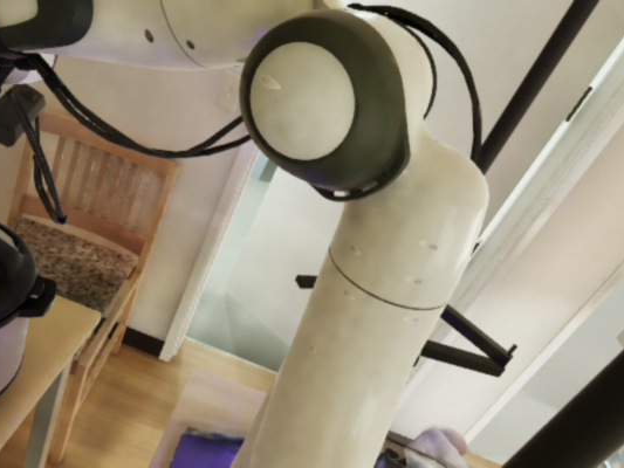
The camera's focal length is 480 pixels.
The wooden chair near (93, 281) is further than the surface at (348, 19) by how much? Around 3.9 ft
Distance of the surface at (560, 298) from the lens? Around 5.5 ft
Does the surface at (454, 204) lie farther from the camera than the surface at (235, 331)? Answer yes or no. No
Relative to the camera, is the surface at (536, 102) nearer than the surface at (242, 270)? Answer yes or no. Yes
i need the depth for the surface at (327, 350) Around 1.3 ft
Compute the norm of the vector from the wooden chair near (93, 281) to the surface at (454, 204). Around 4.5 ft
Find the real distance, not the image one, between the surface at (235, 331) and the surface at (560, 298). Around 4.6 ft
